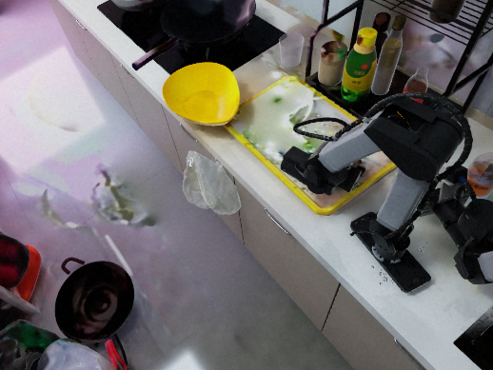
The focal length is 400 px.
1. What's the as-the-crow-flies distance from the yellow bowl seen at <219, 90> to the black pan seen at <96, 315> (feet)?
3.6 feet
2. Would you mind estimating how wide the black pan seen at <96, 315> is (feet)?
1.2 feet
3. Give the depth of the clear plastic bag seen at <210, 183> relative to the camera. Measure in feet.
4.2 feet
4. What distance is the black wok seen at <197, 26> from the camera at (feet)?
4.9 feet
5. How much is the distance from the clear plastic bag seen at <210, 183> to the black wok seen at <197, 26> (feet)?
2.0 feet
6. In terms of distance to the camera, which is greater: the yellow bowl or the black pan seen at <96, 315>?
The black pan
